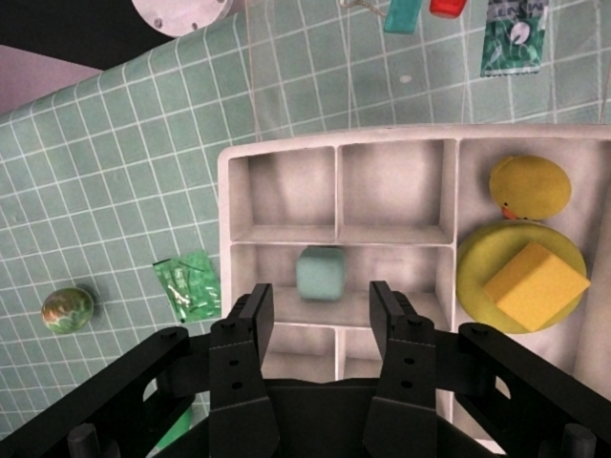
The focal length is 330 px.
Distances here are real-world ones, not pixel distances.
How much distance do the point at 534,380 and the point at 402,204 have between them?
0.129 m

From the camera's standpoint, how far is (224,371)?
80mm

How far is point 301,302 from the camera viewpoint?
20.4 cm

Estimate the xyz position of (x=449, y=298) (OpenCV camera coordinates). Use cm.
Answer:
(7.4, 3.6, 17.1)

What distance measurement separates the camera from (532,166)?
0.513ft

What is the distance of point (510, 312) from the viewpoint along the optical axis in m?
0.164

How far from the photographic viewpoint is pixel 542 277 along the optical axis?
6.18 inches

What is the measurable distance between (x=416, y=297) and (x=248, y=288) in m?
0.105

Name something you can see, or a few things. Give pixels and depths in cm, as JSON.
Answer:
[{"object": "green wrapped packet", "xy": [516, 37], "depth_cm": 21.0}, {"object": "light green small cube", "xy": [323, 273], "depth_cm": 19.1}, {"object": "yellow block", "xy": [545, 292], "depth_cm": 15.9}, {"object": "yellow toy chick", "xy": [536, 193], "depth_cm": 15.2}, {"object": "teal binder clip", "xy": [400, 16], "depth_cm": 22.0}]

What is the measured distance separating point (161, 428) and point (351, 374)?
0.469 ft

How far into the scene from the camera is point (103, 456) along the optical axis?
0.238 feet

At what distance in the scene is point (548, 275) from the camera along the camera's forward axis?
0.513 feet

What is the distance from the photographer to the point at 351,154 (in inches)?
7.74

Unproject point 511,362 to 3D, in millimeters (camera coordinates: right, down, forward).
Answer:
(54, 35, 88)

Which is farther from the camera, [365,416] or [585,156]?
[585,156]

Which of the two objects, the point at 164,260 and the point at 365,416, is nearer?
the point at 365,416

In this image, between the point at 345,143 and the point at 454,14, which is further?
the point at 454,14
